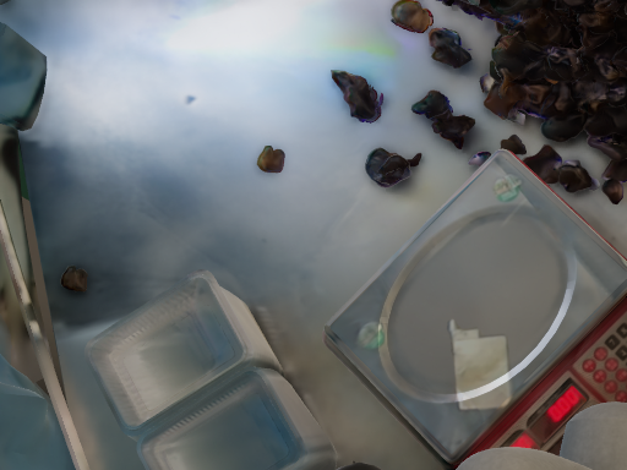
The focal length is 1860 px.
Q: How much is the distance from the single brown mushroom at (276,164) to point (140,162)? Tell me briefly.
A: approx 0.2 meters
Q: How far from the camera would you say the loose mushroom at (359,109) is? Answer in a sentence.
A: It's 2.3 meters away.
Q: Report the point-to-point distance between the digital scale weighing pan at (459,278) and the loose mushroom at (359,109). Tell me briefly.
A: Estimated: 0.3 meters.
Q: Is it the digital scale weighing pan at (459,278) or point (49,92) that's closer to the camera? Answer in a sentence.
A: The closer one is the digital scale weighing pan at (459,278).
